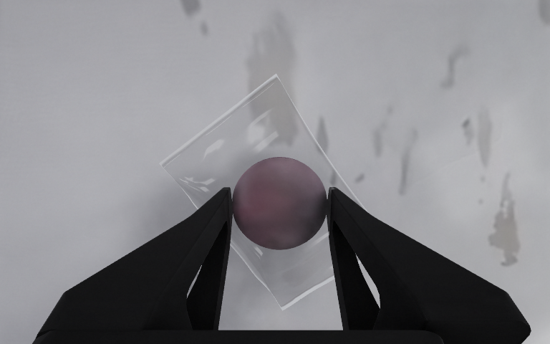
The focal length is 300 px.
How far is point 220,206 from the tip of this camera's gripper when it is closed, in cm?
3.4

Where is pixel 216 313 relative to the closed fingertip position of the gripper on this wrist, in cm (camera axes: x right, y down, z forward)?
(-2.2, 3.8, -2.6)

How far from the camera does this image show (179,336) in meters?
0.05

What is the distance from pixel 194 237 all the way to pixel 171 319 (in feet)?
0.07

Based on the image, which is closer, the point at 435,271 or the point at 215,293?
the point at 435,271

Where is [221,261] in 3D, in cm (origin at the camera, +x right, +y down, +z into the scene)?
(-2.0, 3.3, 11.3)

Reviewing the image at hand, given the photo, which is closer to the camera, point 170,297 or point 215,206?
point 170,297

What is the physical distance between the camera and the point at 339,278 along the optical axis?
112mm

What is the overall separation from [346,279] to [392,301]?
4.4 centimetres

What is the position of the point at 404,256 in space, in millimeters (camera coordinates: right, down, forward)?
(30, 20, 71)

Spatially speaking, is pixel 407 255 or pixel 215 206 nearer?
pixel 407 255

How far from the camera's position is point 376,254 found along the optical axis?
0.07 metres

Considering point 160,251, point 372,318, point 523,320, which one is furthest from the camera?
point 372,318

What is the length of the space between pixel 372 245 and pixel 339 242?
41 mm

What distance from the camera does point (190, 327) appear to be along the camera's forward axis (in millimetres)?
77

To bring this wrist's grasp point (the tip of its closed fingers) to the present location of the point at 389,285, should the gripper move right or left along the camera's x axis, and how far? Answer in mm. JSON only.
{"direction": "right", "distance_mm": 23}

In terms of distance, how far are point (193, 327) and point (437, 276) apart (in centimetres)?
7.7

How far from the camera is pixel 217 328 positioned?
10.7 centimetres

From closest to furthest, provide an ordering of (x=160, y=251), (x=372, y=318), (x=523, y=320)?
(x=523, y=320) → (x=160, y=251) → (x=372, y=318)

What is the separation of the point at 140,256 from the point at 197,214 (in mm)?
27

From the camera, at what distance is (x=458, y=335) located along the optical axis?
55 millimetres

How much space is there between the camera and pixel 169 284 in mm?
62

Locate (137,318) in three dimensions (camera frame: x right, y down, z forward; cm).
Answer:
(-2.4, 2.5, 5.2)

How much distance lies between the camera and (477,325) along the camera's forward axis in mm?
53

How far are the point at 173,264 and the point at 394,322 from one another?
5.0 centimetres

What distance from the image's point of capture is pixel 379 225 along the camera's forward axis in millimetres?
88
